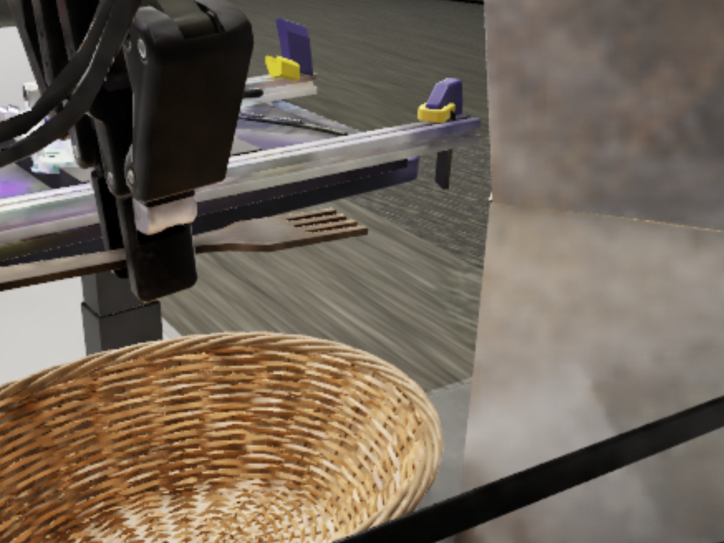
Operator: How far does pixel (370,522) lie from the point of view of this shot? Report lengths in mm.
Robot: Approximately 302 mm
Operator: The utensil at (72,265) is less than 700 mm from camera, true? Write 1 for yes and 0 for no.
Robot: 1
Operator: Is the black dish rack at (529,482) farther from the camera than pixel (166,199), or is it the other way around?
Robot: Pixel (166,199)
Operator: camera to pixel (161,538) distance pls
Report lengths in mm.
Robot: Approximately 372 mm
Operator: Give the depth of pixel (163,126) relative to the camera. Report lengths in mm.
Robot: Approximately 236 mm
Operator: Give the depth of pixel (714,341) relative to the camera. Report lengths in mm.
Robot: Approximately 302 mm
